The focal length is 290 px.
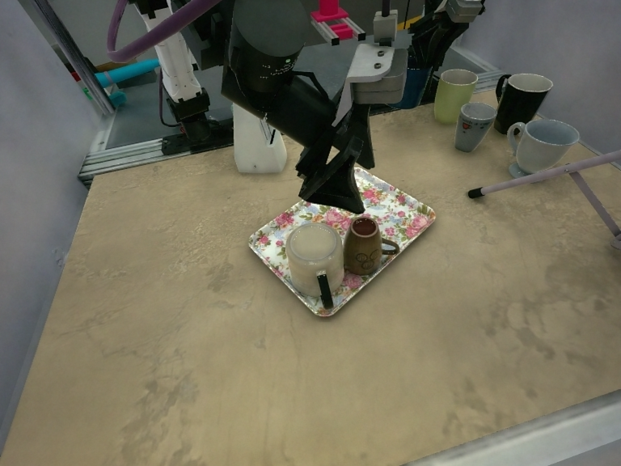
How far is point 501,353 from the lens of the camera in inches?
15.68

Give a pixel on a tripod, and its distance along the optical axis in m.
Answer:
[585, 163], 0.424 m

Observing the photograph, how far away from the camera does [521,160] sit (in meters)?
0.57

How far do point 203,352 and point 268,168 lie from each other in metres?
0.40

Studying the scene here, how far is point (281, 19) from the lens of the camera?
21.8cm

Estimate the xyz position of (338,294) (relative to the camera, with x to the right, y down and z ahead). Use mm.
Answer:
(44, 97, 468)

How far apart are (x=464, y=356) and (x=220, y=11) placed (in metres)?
0.48

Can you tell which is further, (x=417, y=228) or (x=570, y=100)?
(x=570, y=100)

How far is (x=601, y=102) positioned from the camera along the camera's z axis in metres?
0.66

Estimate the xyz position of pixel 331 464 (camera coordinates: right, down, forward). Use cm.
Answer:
(2.4, 26.6, 33.8)

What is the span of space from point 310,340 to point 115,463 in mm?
275

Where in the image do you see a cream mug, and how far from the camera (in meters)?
[318,243], 0.427 meters

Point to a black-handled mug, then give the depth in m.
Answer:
(518, 93), 0.614 m

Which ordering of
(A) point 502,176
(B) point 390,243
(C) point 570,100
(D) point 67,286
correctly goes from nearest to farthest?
(B) point 390,243
(D) point 67,286
(A) point 502,176
(C) point 570,100

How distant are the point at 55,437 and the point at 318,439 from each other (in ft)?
1.10

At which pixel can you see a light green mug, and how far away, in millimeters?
(445, 107), 708 millimeters

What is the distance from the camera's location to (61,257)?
57.5 centimetres

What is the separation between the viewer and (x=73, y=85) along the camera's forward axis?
2.639ft

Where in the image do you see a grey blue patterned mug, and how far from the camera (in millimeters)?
[475, 125], 605 millimeters

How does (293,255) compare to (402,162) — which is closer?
(293,255)

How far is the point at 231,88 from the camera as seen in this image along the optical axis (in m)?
0.28

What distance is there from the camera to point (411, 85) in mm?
609
